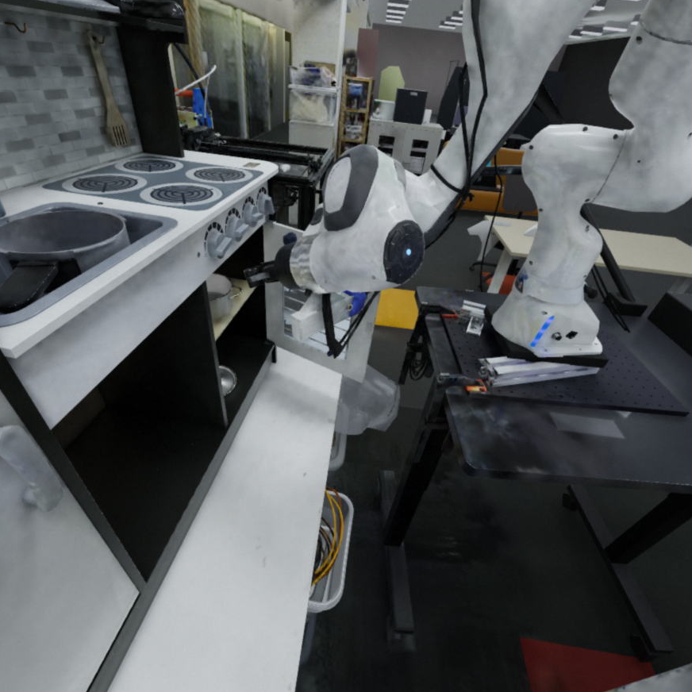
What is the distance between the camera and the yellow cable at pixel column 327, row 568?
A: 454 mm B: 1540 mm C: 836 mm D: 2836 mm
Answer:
C
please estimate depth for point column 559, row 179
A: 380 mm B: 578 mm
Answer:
B
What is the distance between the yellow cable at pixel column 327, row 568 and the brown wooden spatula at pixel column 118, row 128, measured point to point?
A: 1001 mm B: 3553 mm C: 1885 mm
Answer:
A
